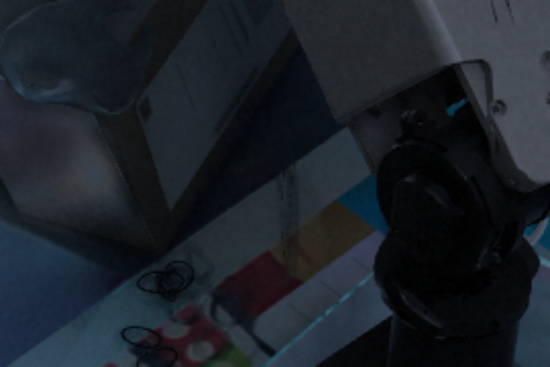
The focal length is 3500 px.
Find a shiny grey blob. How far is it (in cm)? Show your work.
Pixel: (102, 86)
Edge pixels: (0, 35), (148, 66)
Span in the image = √((148 − 0)² + (66 − 35)²) = 151 px
Physical span ≈ 7.6 cm
Depth = focal length × physical span ÷ span in the image = 3500 × 7.6 ÷ 151 = 176.2 cm
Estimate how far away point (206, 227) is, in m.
1.84
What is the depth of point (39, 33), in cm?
175.9
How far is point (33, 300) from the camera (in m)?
1.81
